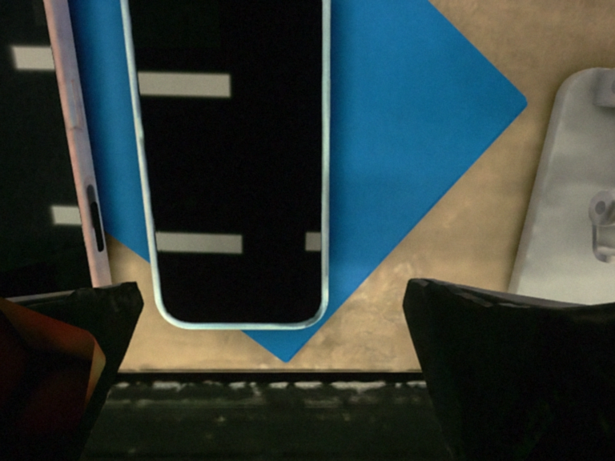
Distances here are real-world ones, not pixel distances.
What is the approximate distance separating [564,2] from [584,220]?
0.291 feet

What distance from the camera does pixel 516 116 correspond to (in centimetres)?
16.7

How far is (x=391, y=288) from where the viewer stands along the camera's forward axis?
18.7cm

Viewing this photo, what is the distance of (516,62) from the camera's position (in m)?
0.16

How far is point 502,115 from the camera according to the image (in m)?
0.17

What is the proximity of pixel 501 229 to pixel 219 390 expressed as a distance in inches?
6.09

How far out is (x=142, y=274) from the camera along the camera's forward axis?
18.5 cm

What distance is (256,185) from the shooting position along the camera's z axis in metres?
0.16

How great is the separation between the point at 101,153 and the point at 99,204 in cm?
2.3

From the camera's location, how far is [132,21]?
143 mm

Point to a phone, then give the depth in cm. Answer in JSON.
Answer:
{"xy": [249, 248], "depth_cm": 16.5}

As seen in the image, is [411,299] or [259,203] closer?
[411,299]

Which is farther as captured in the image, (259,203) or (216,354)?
(216,354)

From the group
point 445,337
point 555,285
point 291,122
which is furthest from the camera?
point 555,285

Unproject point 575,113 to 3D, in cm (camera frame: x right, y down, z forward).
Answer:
(10.7, -4.7, 15.9)

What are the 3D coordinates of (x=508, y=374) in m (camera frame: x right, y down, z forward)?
(0.037, 0.027, 0.074)

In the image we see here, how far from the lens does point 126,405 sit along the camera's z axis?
19.8 centimetres

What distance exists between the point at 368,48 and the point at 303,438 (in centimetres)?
18.7
